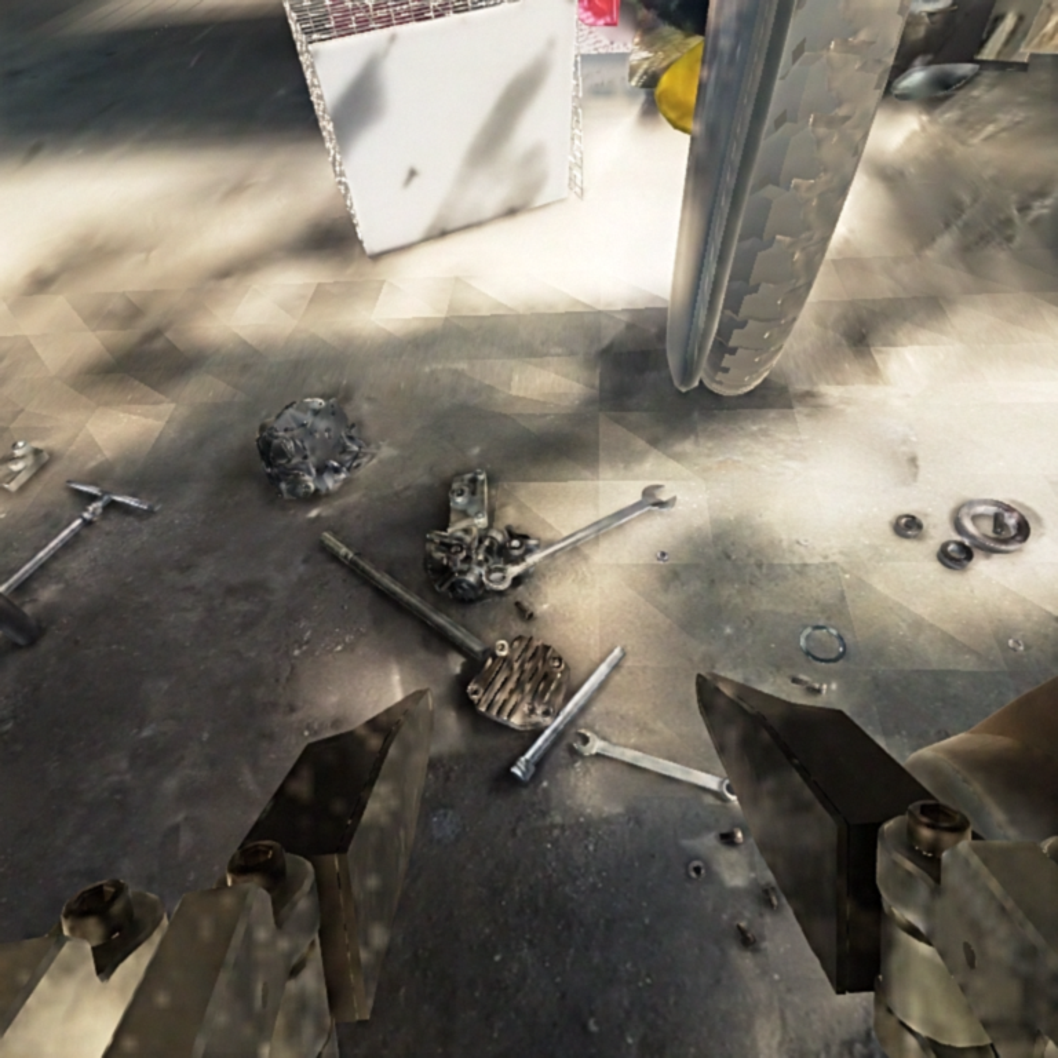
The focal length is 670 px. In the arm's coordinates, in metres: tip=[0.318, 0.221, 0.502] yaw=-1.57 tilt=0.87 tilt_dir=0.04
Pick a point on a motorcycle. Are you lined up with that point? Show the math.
Motorcycle: at (740, 281)
Where the gripper would land if lowered straight down: (594, 981)
Gap right in the image ≈ 0.154 m
Gap up in the image ≈ 0.391 m
Image right, in the arm's axes = (cos(yaw), sin(yaw)) = (cos(-1.57), sin(-1.57)) = (0.001, -1.000)
Image up, in the arm's axes = (-sin(yaw), cos(yaw)) = (1.000, 0.001)
Move = gap right × image right + gap up × image up = 0.154 × (0.001, -1.000) + 0.391 × (1.000, 0.001) = (0.391, -0.154) m
New position = tip + move = (0.318, 0.221) + (0.391, -0.154) = (0.709, 0.067) m
Length of the move = √(0.391² + (-0.154)²) = 0.420 m
Lined up (within 0.02 m)? 0.420 ≥ 0.02, so no
